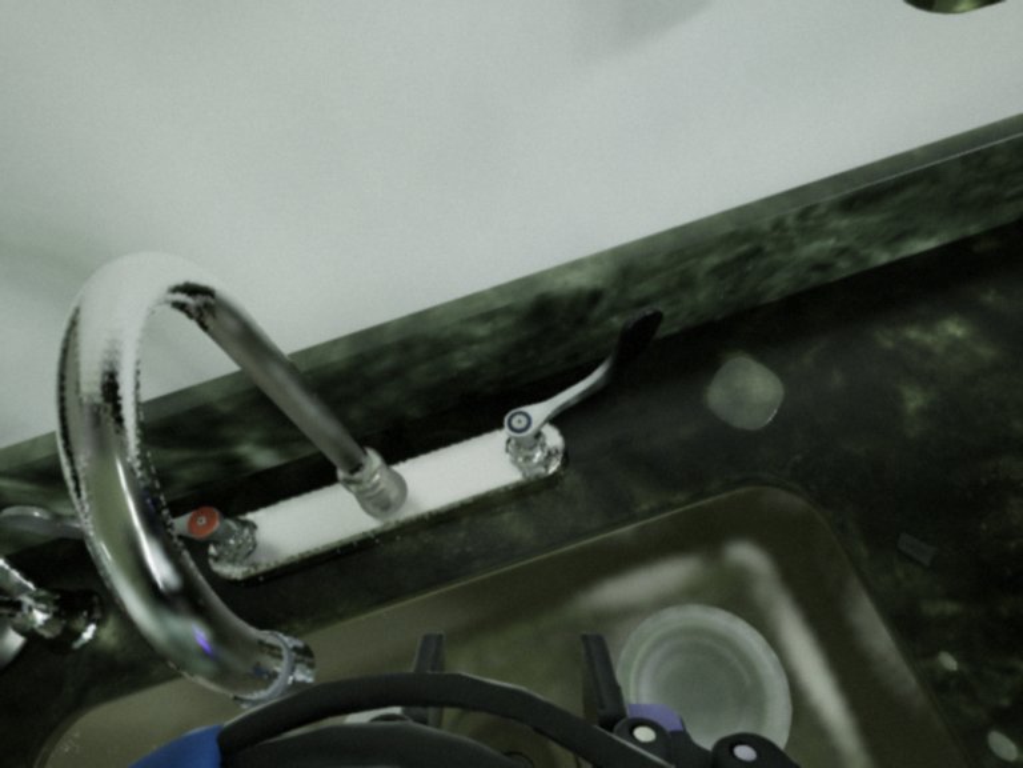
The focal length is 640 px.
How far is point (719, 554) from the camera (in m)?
0.524
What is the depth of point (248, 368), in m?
0.272
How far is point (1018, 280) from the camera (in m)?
0.463
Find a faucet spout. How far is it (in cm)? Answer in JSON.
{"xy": [105, 426], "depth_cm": 15.2}
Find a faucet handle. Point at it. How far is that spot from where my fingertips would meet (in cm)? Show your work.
Where the fingertips would meet: at (513, 663), depth ≈ 17.7 cm
Faucet handle: at (545, 411), depth ≈ 39.4 cm
Ahead = object depth - fingertip depth = 39.4 - 17.7 = 21.7 cm
Right of the fingertips ≈ 2.0 cm
Down from the fingertips ≈ -6.0 cm
Distance = sqrt(ahead^2 + right^2 + down^2) = sqrt(21.7^2 + 2.0^2 + (-6.0)^2) = 22.6 cm
